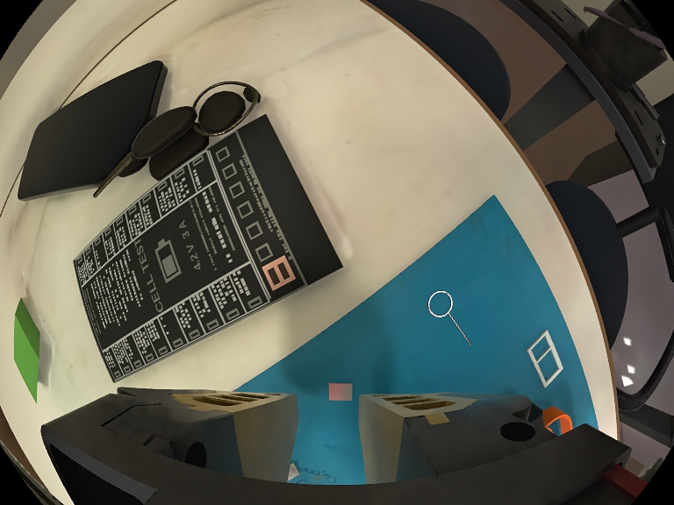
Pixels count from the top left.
### Calculate the distance from the black rectangular board seen at (154, 255) to the point at (556, 408).
213 millimeters

### Could you estimate how far the black rectangular board seen at (154, 255) is from the camera?
103 millimeters

### Tell me the distance from the viewpoint to the point at (161, 325).
101 millimeters

